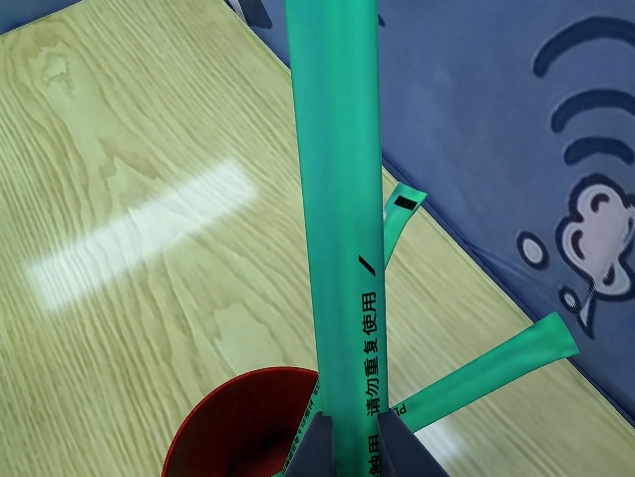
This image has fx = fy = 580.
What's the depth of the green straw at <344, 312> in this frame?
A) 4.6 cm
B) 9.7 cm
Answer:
B
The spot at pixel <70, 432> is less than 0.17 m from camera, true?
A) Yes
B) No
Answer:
B
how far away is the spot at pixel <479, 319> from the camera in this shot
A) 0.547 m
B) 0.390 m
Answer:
B
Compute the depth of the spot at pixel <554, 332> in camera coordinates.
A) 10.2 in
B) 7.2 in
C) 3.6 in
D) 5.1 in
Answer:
B
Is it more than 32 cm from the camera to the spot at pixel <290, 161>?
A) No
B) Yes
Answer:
B
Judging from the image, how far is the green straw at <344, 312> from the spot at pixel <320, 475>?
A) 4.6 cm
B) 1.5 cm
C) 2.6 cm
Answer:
C
